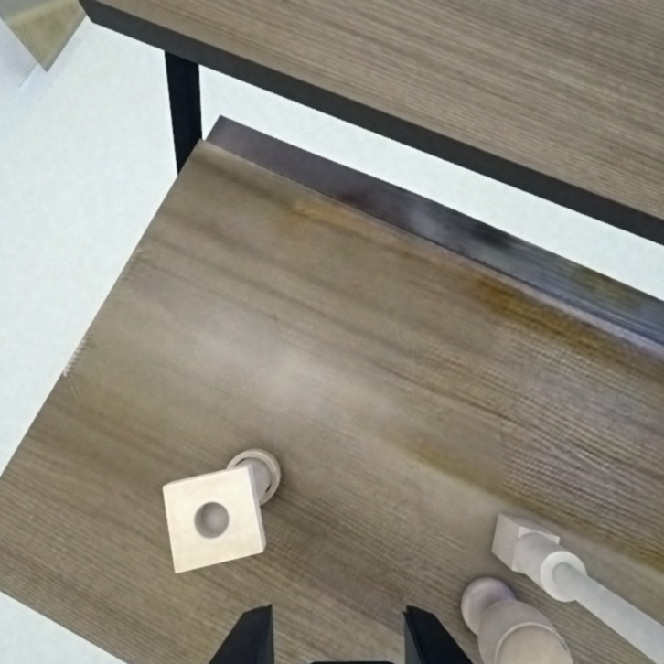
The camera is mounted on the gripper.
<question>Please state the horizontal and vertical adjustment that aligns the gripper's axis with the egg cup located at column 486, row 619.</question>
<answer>98 mm right, 53 mm down</answer>
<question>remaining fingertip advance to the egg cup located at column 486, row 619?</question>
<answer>85 mm</answer>
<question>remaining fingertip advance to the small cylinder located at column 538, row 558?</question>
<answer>75 mm</answer>
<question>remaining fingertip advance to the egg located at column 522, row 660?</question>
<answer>56 mm</answer>
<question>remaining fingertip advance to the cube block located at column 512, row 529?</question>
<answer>108 mm</answer>
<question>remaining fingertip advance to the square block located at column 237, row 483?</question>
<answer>34 mm</answer>
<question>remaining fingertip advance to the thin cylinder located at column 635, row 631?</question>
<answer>15 mm</answer>
